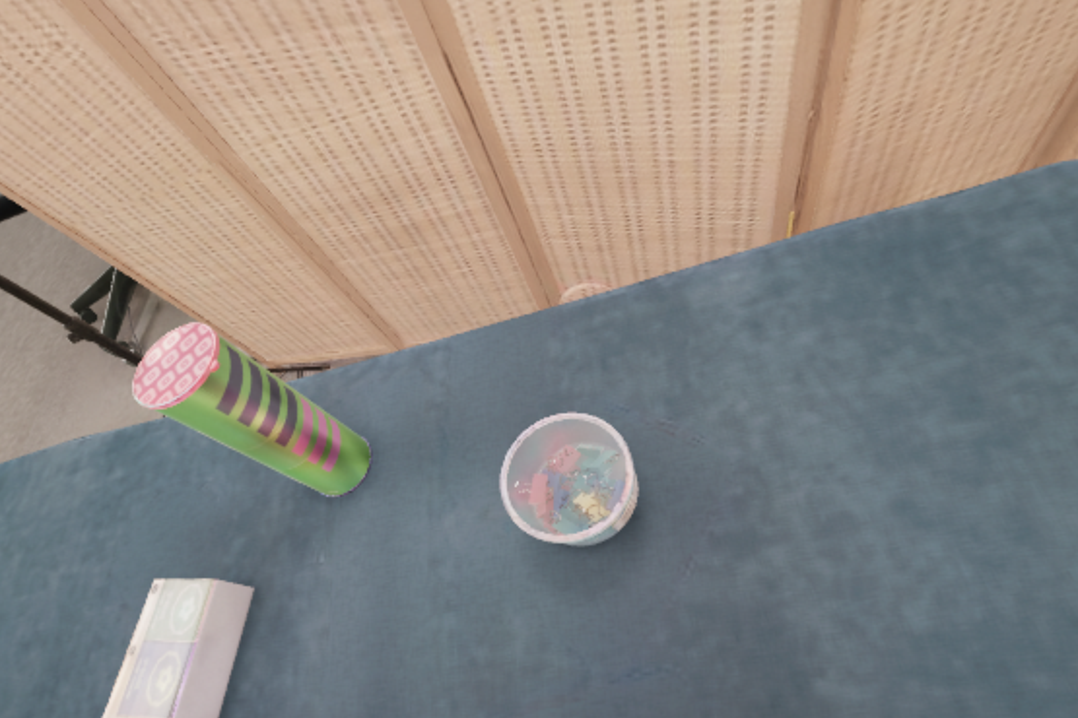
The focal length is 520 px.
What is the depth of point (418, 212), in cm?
102.5
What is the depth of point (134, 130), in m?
0.932
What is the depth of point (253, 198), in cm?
105.1
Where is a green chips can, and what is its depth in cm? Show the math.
Location: (247, 416)
Endpoints: (251, 457), (297, 392)
Size in pixels = √((297 − 251)² + (457 − 392)²) = 80 px
Actual size ≈ 6.6 cm
Depth = focal length × actual size ÷ size in pixels = 520 × 6.6 ÷ 80 = 42.9 cm
